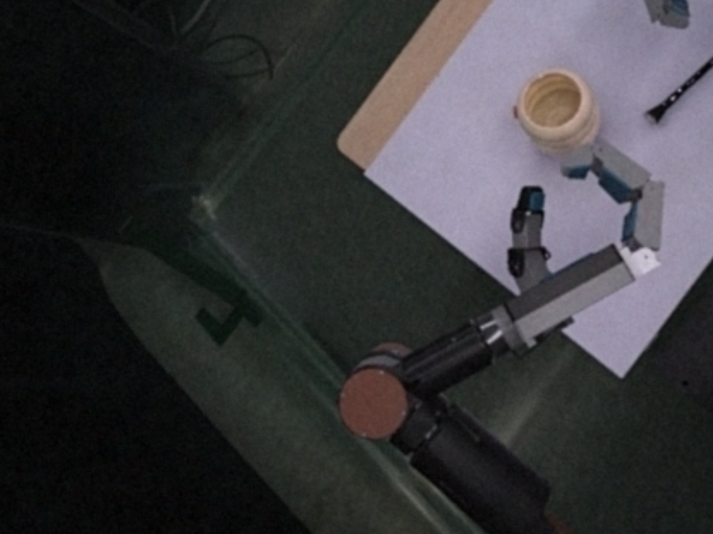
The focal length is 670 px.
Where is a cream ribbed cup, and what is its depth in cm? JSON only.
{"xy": [548, 102], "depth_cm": 100.0}
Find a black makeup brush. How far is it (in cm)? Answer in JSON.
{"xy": [657, 115], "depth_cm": 92.7}
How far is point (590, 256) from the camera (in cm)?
58.8
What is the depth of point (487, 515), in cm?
64.0
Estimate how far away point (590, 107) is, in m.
0.889
